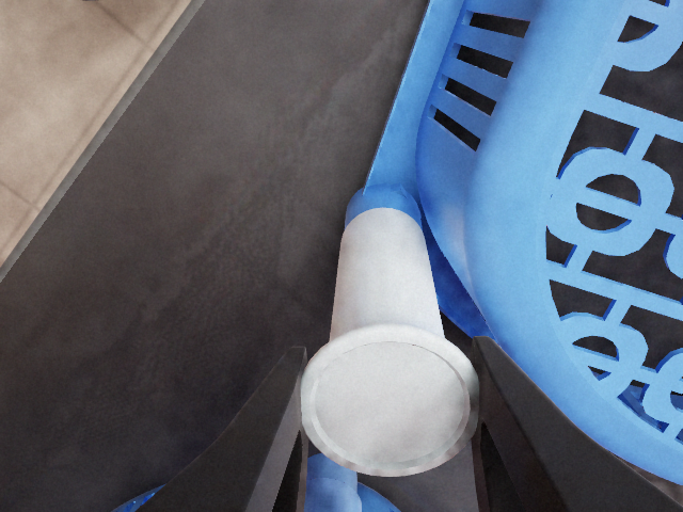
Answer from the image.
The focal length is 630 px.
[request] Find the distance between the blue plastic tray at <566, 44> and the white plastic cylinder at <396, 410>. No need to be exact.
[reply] The Euclidean distance from the blue plastic tray at <566, 44> to the white plastic cylinder at <396, 410> measures 0.07 m.
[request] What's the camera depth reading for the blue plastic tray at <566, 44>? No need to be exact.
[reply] The distance from the camera to the blue plastic tray at <566, 44> is 0.11 m.
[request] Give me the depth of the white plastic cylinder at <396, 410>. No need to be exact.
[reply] The white plastic cylinder at <396, 410> is at a depth of 0.11 m.
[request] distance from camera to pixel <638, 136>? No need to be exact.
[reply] The distance from the camera to pixel <638, 136> comes out to 0.11 m.
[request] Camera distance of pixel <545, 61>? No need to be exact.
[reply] Along the camera's viewing axis, pixel <545, 61> is 0.11 m out.
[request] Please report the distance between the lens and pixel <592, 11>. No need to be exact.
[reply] The distance from the camera to pixel <592, 11> is 0.10 m.
